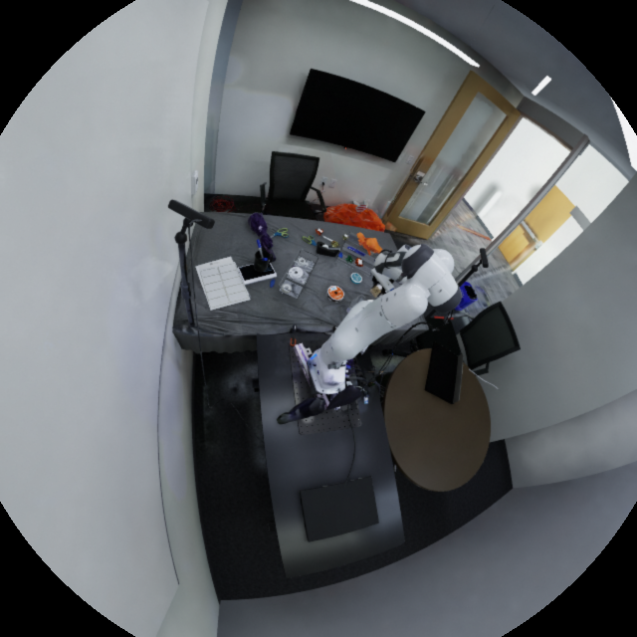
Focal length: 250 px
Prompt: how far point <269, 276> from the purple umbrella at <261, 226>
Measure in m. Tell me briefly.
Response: approx 0.38 m

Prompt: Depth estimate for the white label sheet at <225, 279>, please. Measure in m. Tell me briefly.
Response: Somewhere near 1.31 m.

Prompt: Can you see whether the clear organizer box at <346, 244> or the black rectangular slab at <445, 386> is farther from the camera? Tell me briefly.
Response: It would be the clear organizer box.

